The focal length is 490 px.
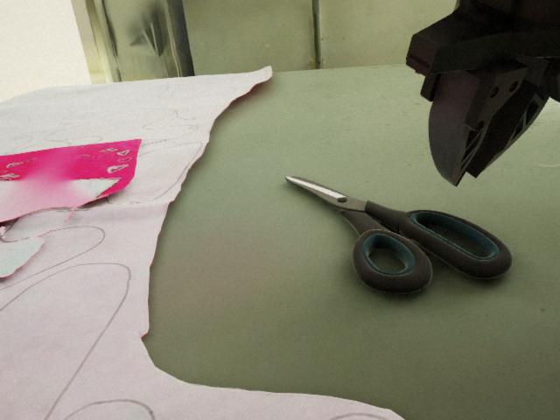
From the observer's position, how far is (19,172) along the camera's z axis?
1.720 feet

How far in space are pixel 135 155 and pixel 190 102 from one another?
236mm

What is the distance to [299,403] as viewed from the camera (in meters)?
0.215

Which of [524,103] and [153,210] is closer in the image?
[524,103]

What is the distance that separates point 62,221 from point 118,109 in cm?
40.6

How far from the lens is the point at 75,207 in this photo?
419 millimetres

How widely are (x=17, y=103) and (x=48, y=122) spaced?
168mm

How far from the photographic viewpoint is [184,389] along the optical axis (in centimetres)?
22.9

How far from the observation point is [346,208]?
0.375m

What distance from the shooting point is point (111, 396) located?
0.230 m

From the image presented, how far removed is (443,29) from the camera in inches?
8.87

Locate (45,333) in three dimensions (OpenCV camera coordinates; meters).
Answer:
(-0.131, 0.069, 0.274)

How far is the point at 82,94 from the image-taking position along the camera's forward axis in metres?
0.907

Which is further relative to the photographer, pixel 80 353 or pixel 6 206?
pixel 6 206

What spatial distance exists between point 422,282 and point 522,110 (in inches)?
4.54

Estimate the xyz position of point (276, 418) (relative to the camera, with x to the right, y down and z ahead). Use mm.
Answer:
(-1, 89, 209)

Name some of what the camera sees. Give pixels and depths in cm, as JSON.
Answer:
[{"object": "black handled scissors", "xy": [411, 283], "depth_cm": 27.6}]

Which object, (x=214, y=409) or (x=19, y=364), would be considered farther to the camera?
(x=19, y=364)
